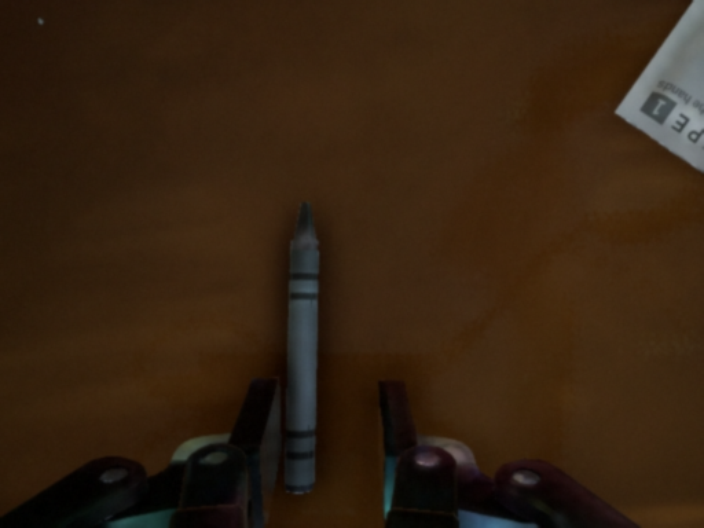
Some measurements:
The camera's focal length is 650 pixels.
Prompt: left/right distance from the fingertips to the spot at pixel (x=105, y=293)
Roughly is fine. Say it as you would aloud.
Response: Seven centimetres to the left.

Prompt: To get my fingers lined up with the spot at pixel (x=491, y=54), which way and how far do I move sideways? Roughly is fine. Say it as you would aloud.
Response: Five centimetres to the right.

Prompt: Given the gripper's current pointing direction, how far ahead of the fingertips is the spot at pixel (x=118, y=231)? Roughly is fine. Say it as you would aloud.
Response: Three centimetres.

